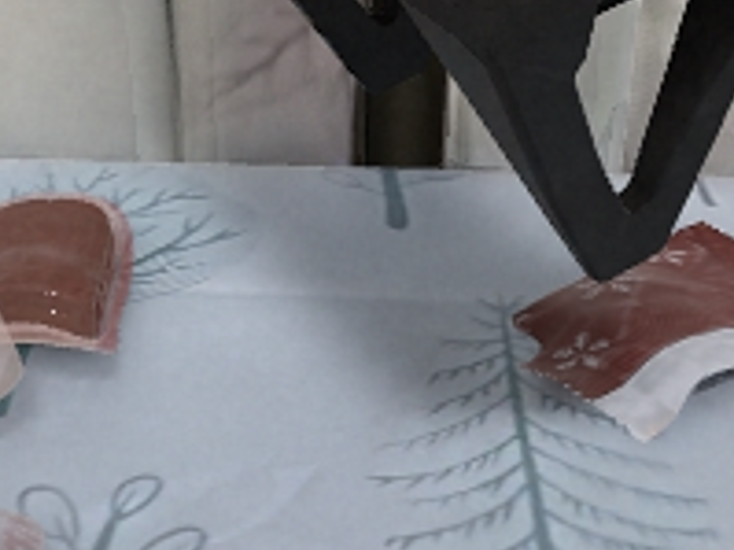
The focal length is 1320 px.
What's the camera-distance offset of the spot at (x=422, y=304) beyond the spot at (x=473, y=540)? 0.077 m
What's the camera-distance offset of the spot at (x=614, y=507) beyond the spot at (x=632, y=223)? 0.048 m
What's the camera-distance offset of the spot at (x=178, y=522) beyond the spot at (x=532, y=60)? 0.091 m
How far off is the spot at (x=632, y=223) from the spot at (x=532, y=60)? 0.059 m
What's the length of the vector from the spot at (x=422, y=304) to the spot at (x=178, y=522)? 0.099 m
